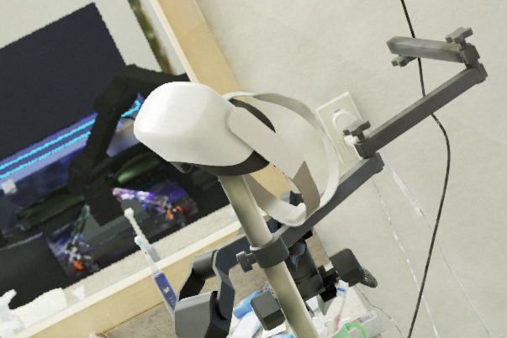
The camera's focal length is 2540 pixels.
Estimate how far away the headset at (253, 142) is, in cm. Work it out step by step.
Actual size ≈ 27.9 cm
Edge pixels: (153, 91), (337, 185)
Size in pixels = sqrt((337 - 153)^2 + (185 - 91)^2) = 207 px
Depth = focal length * actual size / size in pixels = 2540 * 27.9 / 207 = 342.3 cm
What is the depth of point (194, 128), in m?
3.133
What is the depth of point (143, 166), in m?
4.422
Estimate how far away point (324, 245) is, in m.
4.542
